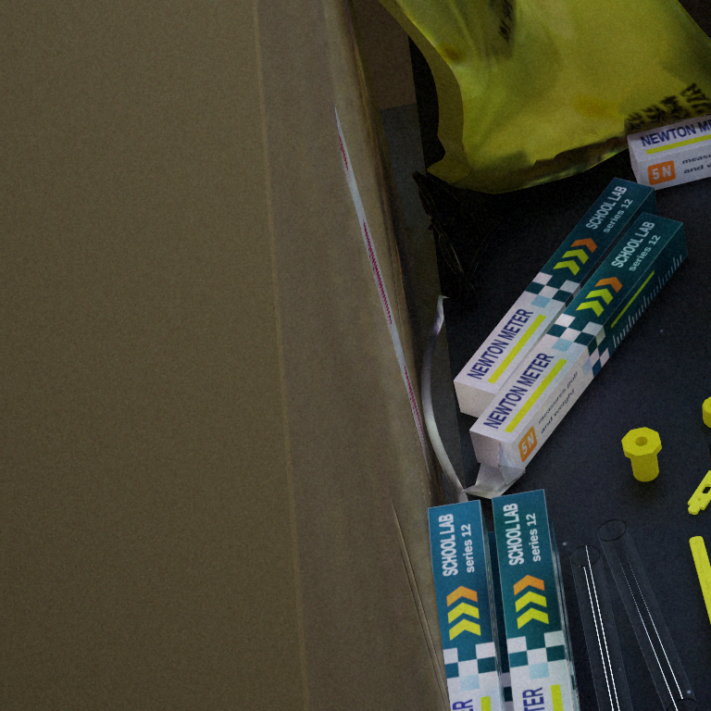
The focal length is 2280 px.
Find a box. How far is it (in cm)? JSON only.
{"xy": [541, 590], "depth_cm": 128.9}
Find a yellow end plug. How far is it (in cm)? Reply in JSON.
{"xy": [639, 440], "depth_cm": 140.8}
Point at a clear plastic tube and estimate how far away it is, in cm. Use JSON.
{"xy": [589, 568], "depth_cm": 134.6}
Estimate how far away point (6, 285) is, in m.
0.829
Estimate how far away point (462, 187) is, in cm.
162.5
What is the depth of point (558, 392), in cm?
144.8
